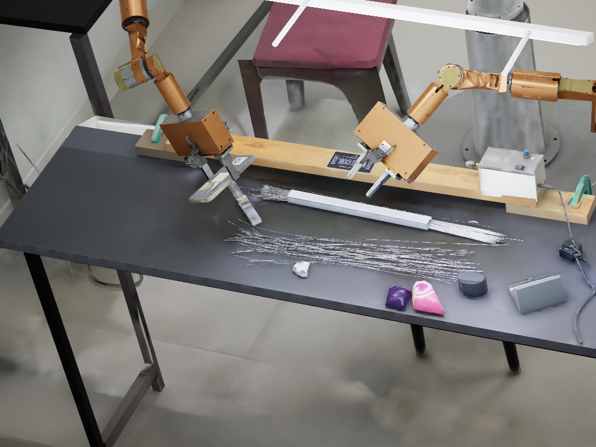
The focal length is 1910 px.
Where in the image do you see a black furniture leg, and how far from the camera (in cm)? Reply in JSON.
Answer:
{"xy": [514, 364], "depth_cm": 474.0}

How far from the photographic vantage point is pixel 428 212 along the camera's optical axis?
13.294ft

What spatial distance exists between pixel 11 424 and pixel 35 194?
2.824 feet

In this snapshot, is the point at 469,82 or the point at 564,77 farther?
the point at 564,77

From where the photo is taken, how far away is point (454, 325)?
379.7cm

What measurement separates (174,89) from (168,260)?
371 millimetres

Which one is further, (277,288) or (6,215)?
(6,215)

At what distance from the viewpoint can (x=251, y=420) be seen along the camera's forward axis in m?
4.802

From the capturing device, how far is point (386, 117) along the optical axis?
12.761 ft

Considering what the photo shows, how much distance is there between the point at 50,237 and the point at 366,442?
3.291 feet

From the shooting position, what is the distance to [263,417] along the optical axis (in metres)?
4.802

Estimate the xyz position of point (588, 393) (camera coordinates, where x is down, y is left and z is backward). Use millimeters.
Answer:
(418, -714, -4687)

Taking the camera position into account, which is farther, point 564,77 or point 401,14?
point 564,77

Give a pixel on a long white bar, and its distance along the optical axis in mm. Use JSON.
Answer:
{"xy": [374, 215], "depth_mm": 4052}

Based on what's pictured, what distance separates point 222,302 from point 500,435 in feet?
2.990

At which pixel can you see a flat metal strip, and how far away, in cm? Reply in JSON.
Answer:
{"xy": [242, 199], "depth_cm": 416.4}

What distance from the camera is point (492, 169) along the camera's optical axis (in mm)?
3945

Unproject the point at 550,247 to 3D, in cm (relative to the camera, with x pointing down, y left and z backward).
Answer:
(5.0, -51.8, -391.1)

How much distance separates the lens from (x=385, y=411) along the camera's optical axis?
4.752m

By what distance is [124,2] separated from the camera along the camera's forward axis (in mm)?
4045
